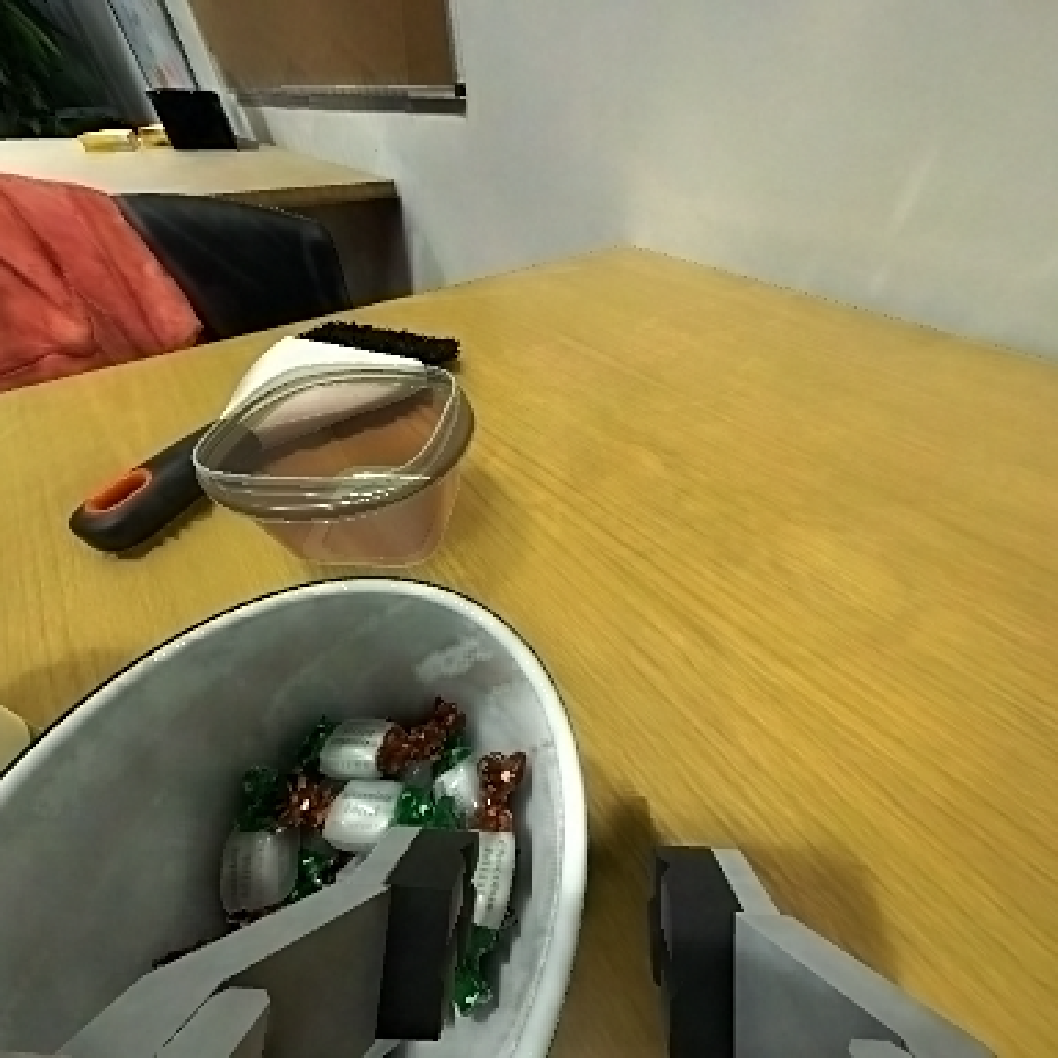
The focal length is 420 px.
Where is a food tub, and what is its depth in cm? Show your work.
Position in the image: (392, 502)
Edge pixels: (193, 456), (459, 468)
Size in pixels = √((459 - 193)² + (468 - 456)²) = 266 px
True size ≈ 11.4 cm
Depth = focal length · true size / size in pixels = 420 · 11.4 / 266 = 18.0 cm
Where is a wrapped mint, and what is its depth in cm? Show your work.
Position in the image: (392, 748)
Edge pixels: (298, 744), (451, 755)
Size in pixels = √((451 - 298)² + (755 - 744)²) = 153 px
True size ≈ 5.4 cm
Depth = focal length · true size / size in pixels = 420 · 5.4 / 153 = 14.8 cm
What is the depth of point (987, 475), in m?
0.305
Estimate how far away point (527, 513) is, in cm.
26.8
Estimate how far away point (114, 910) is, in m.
0.102
